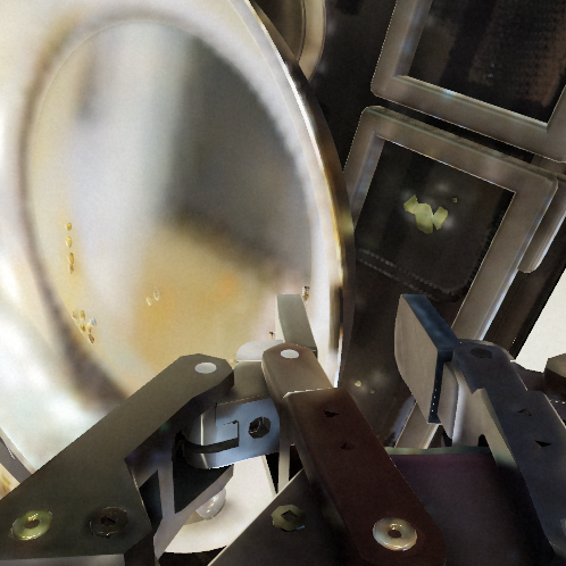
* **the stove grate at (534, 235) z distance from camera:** 0.18 m
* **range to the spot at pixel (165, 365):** 0.29 m
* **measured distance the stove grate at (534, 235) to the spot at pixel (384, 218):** 0.08 m
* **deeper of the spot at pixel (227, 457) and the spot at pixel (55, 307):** the spot at pixel (55, 307)
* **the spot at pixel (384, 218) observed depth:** 0.25 m
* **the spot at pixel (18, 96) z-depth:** 0.30 m
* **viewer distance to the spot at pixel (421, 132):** 0.19 m
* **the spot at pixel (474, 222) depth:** 0.23 m
